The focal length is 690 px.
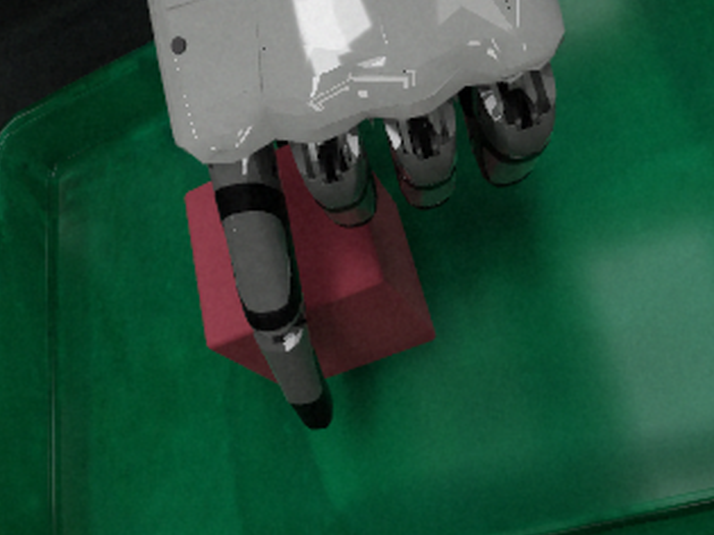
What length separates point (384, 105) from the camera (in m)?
0.135

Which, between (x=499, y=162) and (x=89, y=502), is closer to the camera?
(x=499, y=162)

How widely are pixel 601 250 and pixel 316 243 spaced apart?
0.097 meters

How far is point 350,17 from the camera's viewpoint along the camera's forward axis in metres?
0.132

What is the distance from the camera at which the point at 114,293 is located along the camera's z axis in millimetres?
307

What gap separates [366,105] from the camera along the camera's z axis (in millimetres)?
136

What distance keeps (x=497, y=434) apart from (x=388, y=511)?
0.145 ft

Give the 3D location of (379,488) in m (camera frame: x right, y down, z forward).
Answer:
(0.008, 0.075, 0.230)

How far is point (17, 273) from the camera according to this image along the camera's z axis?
0.313 meters

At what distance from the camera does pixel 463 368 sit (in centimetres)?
23.5

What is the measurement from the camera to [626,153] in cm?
24.4

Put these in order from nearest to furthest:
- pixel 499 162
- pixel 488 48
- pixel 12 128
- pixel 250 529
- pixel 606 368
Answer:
pixel 488 48
pixel 499 162
pixel 606 368
pixel 250 529
pixel 12 128

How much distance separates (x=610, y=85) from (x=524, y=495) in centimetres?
14.7

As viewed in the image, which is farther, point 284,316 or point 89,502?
point 89,502

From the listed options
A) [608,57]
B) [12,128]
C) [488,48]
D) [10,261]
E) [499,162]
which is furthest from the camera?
[12,128]

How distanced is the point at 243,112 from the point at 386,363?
132 millimetres

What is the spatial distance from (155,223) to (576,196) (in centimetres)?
18.2

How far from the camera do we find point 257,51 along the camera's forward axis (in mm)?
135

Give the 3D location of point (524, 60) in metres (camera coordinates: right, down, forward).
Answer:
(0.031, -0.038, 0.132)

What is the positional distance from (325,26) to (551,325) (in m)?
0.136

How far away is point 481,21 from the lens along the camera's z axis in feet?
0.431

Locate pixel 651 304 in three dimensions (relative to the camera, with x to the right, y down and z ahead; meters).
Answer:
(0.092, 0.012, 0.222)

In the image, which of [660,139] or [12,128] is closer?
[660,139]
